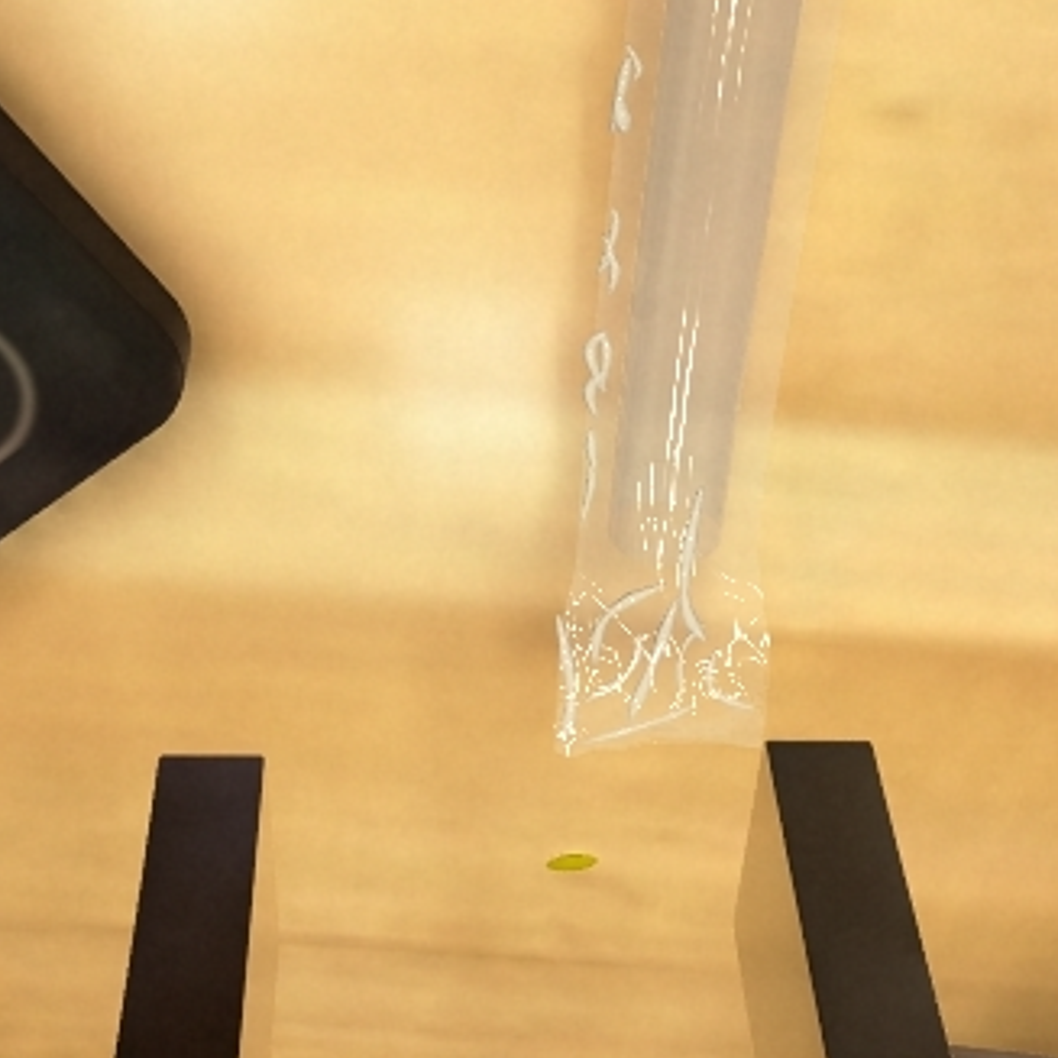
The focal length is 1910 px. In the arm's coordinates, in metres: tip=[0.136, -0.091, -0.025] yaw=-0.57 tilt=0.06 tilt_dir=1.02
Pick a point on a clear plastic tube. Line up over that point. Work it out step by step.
Clear plastic tube: at (723, 72)
Going straight down, the gripper lands at: (494, 395)
Error right in the picture ≈ 0.019 m
Error up in the picture ≈ 0.039 m
Picture right, in the arm's axes = (cos(yaw), sin(yaw)) = (cos(-0.57), sin(-0.57)) = (0.842, -0.540)
Picture up, in the arm's axes = (-sin(yaw), cos(yaw)) = (0.540, 0.842)
Move = error right × picture right + error up × picture up = 0.019 × (0.842, -0.540) + 0.039 × (0.540, 0.842) = (0.037, 0.023) m
Goal = tip + move = (0.136, -0.091) + (0.037, 0.023) = (0.173, -0.068) m
Length of the move = √(0.037² + 0.023²) = 0.044 m
Lined up before moving (within 0.02 m)? 0.044 ≥ 0.02, so no
